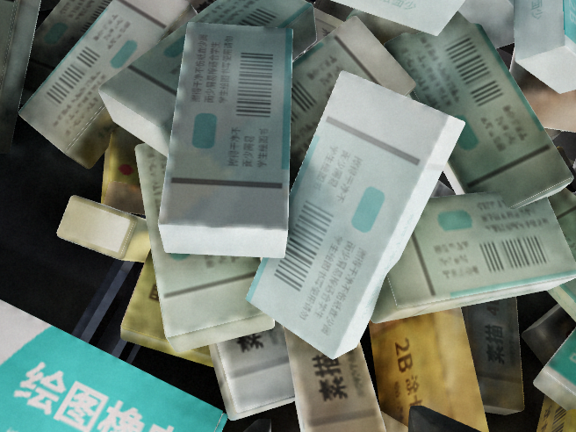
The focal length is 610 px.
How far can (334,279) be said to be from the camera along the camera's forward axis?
124mm

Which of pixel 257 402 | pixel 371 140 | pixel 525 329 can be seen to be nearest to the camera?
pixel 371 140

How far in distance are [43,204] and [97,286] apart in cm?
3.2

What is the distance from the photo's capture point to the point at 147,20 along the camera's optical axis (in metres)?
0.170

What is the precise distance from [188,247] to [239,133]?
0.084 ft

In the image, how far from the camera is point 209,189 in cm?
11.8

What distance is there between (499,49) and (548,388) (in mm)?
120

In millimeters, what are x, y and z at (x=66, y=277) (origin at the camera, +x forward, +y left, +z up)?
(180, 66, -18)

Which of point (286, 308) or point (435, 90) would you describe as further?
point (435, 90)

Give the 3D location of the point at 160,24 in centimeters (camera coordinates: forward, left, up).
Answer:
(16.8, 3.5, 5.3)

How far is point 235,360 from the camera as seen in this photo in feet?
0.479

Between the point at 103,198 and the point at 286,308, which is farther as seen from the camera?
the point at 103,198

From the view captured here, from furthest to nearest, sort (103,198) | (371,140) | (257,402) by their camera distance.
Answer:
(103,198)
(257,402)
(371,140)

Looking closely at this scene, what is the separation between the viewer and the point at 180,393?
0.140m

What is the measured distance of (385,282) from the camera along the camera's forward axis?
127 mm

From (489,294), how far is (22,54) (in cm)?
14.6

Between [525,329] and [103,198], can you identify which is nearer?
[103,198]

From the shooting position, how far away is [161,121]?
0.137 m

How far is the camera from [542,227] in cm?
14.8

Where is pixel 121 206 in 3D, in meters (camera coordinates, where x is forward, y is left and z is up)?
(0.171, 0.047, 0.003)

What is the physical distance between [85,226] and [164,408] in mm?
47

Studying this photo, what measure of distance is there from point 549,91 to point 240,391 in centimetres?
11.7

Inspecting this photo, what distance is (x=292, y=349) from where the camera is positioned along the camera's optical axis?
0.485 ft
